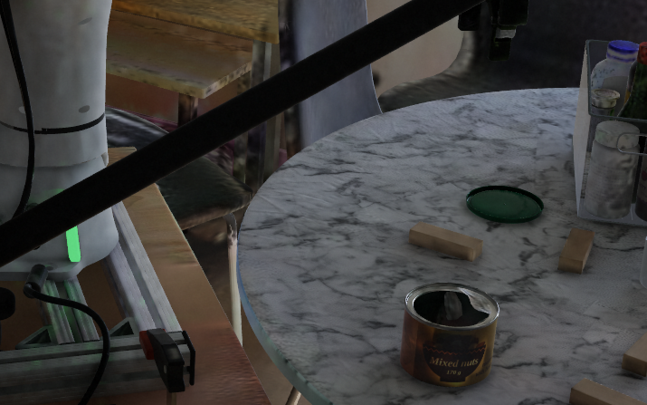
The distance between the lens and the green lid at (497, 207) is 5.7 feet.
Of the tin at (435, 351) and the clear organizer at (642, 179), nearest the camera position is the tin.
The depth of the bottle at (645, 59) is 5.6 feet.
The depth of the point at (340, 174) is 5.9 feet.
